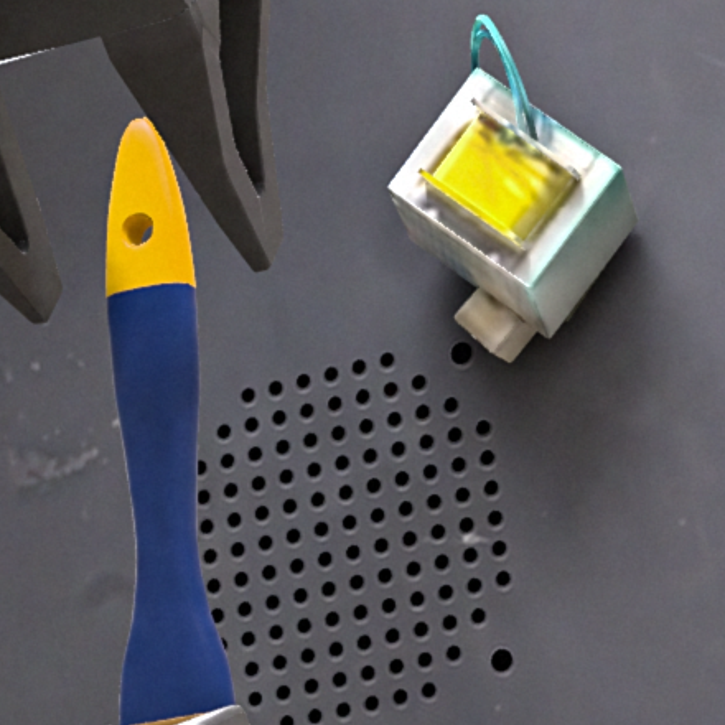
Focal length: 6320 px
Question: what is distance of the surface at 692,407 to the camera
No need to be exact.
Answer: Around 1.4 m

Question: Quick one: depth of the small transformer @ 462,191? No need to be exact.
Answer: Around 1.4 m

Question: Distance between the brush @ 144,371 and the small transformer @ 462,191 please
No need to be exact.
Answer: Around 0.1 m

